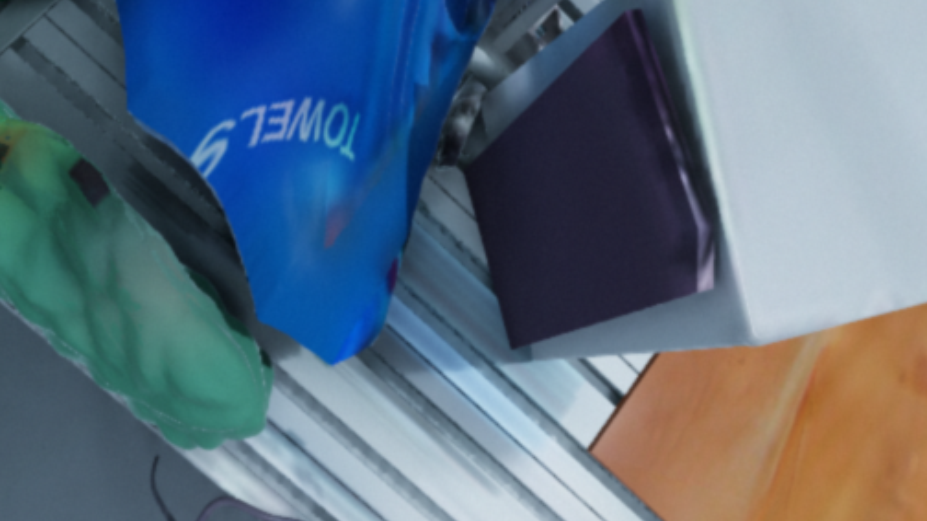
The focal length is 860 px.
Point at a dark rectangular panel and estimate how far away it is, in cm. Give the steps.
Position in the image: (554, 229)
Edges: (550, 84), (621, 316)
Size in pixels = √((621 − 550)² + (316 − 84)²) = 243 px
Physical size ≈ 11.8 cm
Distance from the camera = focal length × physical size ÷ size in pixels = 860 × 11.8 ÷ 243 = 41.8 cm
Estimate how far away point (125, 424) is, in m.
1.19
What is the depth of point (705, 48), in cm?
35.7
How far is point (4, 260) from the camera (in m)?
0.41
